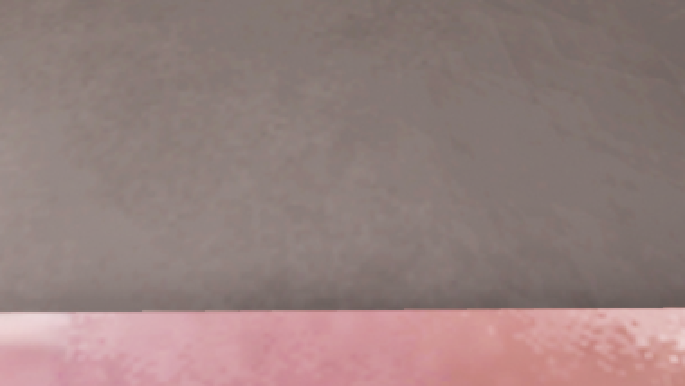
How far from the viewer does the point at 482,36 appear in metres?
0.18

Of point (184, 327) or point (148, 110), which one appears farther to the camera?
point (148, 110)

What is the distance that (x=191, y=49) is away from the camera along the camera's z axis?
0.18 m

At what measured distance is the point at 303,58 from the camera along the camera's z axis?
0.18 m

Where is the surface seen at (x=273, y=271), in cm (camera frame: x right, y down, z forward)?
(-1.0, 1.2, 14.7)

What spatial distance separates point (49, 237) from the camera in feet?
0.50

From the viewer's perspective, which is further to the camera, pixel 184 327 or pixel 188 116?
pixel 188 116

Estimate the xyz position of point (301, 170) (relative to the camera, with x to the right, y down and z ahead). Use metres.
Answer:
(-0.007, -0.004, 0.159)

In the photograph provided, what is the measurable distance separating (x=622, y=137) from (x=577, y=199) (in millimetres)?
16

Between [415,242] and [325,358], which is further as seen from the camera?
[415,242]

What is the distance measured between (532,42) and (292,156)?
5.0 centimetres

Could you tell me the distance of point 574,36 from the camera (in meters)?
0.18

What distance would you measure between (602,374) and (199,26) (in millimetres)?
101

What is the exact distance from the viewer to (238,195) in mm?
156

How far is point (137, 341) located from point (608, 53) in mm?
99

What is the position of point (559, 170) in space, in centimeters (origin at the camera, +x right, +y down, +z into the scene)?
(3.5, -0.4, 15.7)

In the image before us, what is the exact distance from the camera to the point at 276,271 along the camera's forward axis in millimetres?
147

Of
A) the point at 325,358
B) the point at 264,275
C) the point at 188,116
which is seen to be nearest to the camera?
the point at 325,358

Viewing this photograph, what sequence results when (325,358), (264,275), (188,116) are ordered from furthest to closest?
1. (188,116)
2. (264,275)
3. (325,358)

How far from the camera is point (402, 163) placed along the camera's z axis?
15.9 cm

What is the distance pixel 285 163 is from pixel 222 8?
0.136ft

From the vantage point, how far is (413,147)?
16.1 centimetres

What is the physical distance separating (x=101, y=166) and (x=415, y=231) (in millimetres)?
53
